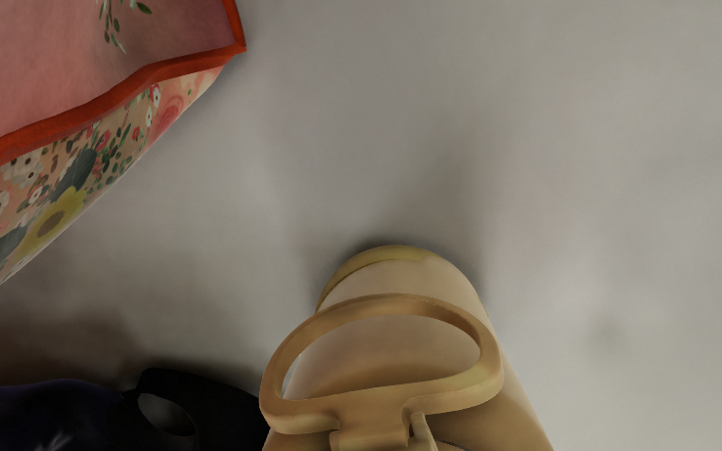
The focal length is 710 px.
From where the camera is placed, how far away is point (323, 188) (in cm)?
38.1

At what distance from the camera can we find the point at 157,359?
0.40 metres

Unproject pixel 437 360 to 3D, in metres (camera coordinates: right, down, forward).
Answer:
(0.022, 0.038, 0.201)

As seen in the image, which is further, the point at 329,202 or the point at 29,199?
the point at 329,202

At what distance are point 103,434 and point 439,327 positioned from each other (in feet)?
0.66

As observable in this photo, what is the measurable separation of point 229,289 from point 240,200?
49 millimetres

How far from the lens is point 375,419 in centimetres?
16.1

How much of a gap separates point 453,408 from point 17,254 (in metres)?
0.19

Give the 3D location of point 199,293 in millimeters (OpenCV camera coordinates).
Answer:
(-88, 37, 393)

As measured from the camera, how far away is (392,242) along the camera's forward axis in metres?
0.38

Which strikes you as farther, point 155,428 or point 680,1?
point 155,428

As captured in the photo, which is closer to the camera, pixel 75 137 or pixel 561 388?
pixel 75 137

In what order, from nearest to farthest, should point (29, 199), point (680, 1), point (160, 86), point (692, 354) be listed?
point (29, 199) → point (160, 86) → point (680, 1) → point (692, 354)

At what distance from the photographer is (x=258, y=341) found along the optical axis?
395 mm

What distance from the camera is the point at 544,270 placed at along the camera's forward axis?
382mm

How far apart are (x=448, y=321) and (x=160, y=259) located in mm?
232

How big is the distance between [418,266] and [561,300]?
0.334 ft

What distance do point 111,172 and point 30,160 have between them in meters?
0.07

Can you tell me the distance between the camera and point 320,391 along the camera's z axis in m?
0.20

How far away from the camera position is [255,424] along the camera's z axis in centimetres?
37.6

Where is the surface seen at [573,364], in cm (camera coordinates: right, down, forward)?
(11.8, 7.7, 38.9)

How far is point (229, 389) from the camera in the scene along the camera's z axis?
383 mm

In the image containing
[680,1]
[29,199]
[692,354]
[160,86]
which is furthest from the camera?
[692,354]
